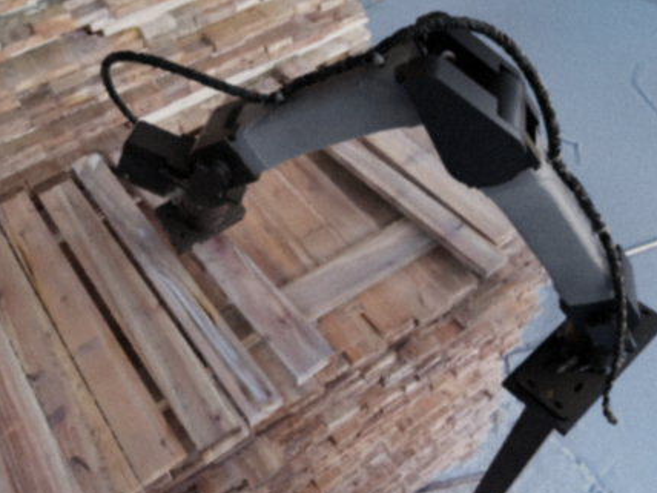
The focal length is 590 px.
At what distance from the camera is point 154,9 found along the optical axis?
0.86 m

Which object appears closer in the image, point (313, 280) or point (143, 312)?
point (143, 312)

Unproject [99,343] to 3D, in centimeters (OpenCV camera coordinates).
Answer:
(-28.2, 11.9, 69.5)

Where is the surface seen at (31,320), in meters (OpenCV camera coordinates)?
(-0.380, 0.095, 0.717)

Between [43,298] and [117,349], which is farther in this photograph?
[43,298]

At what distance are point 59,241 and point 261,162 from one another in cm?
46.6

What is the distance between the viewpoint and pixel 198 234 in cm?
71.6

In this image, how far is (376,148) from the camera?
0.92 m

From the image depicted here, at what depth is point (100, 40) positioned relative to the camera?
84.0cm

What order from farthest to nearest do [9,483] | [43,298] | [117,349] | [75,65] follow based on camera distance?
[75,65], [43,298], [117,349], [9,483]

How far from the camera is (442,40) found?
0.50m

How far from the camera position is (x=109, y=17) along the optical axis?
2.714ft

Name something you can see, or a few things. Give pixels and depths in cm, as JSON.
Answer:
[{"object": "wooden slat", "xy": [290, 327], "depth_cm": 69.5}]

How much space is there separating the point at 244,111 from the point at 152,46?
1.319ft

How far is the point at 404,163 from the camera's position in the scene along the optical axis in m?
0.90

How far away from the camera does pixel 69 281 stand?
0.75m

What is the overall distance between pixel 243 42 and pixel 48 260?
0.49 meters

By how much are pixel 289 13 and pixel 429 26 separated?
59.6 centimetres
